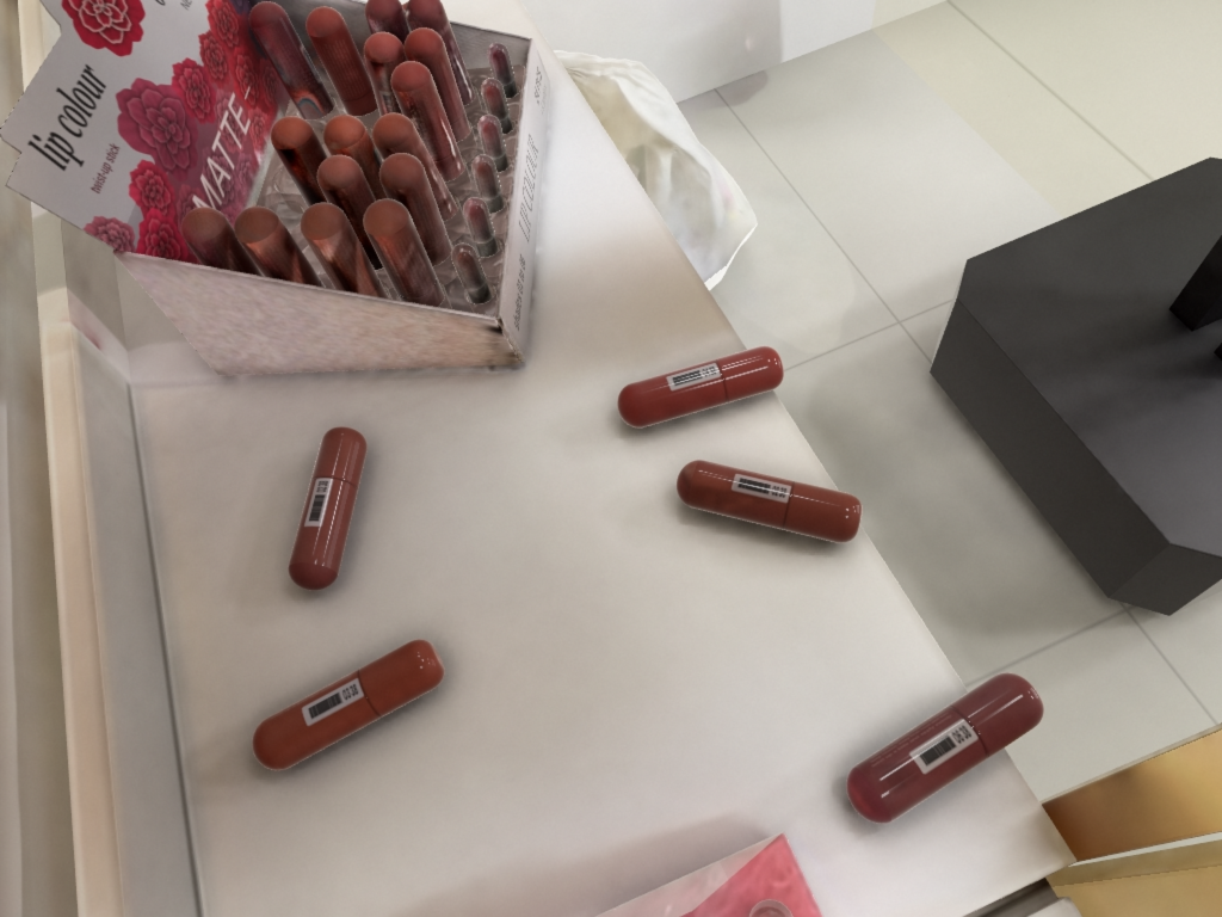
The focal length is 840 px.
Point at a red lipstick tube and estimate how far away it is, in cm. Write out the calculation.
Position in the image: (727, 500)
Opposite edges: (678, 478), (860, 522)
Apparent size = sqrt((860 - 678)^2 + (522 - 478)^2) = 187 px
Actual size ≈ 7.8 cm
Distance from the camera = focal length * actual size / apparent size = 840 * 7.8 / 187 = 35.0 cm
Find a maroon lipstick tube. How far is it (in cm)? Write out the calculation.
Position in the image: (1003, 708)
Opposite edges: (853, 807), (1033, 687)
Apparent size = sqrt((1033 - 853)^2 + (807 - 687)^2) = 216 px
Actual size ≈ 7.9 cm
Distance from the camera = focal length * actual size / apparent size = 840 * 7.9 / 216 = 30.7 cm
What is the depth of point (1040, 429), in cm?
129.1
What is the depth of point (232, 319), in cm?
40.6
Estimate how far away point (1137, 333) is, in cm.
128.7
